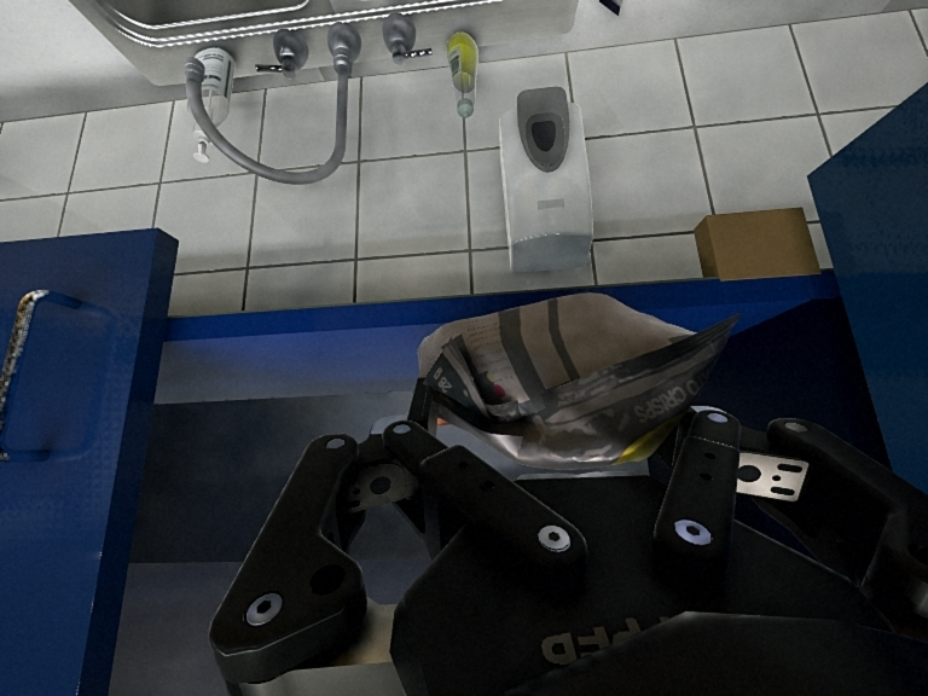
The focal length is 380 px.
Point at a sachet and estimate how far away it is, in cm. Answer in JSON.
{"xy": [541, 405], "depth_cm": 13.5}
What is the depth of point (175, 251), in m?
0.29
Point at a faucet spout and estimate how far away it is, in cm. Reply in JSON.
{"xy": [212, 133], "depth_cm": 51.9}
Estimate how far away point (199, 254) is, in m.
0.71
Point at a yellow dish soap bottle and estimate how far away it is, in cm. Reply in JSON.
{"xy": [462, 50], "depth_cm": 67.4}
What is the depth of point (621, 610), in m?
0.06
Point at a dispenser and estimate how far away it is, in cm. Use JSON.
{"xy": [540, 111], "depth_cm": 57.6}
